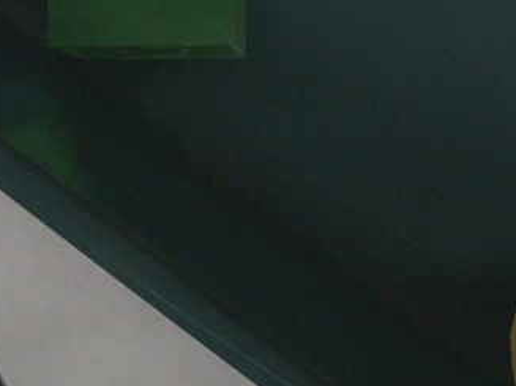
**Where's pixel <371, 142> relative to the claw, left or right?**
Right

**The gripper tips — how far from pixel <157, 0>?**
8.2 cm

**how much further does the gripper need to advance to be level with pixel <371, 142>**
8.8 cm

